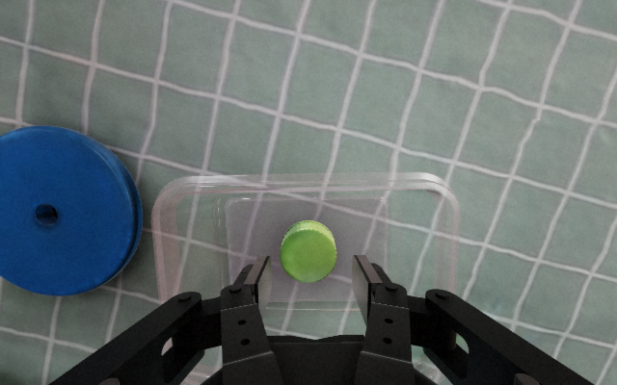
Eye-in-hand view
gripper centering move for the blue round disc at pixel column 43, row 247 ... Left by 6.6 in / up by 0.4 in.
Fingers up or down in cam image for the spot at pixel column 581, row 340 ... Down.
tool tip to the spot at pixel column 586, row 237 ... 7.4 in.
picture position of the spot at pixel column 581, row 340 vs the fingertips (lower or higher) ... Lower.
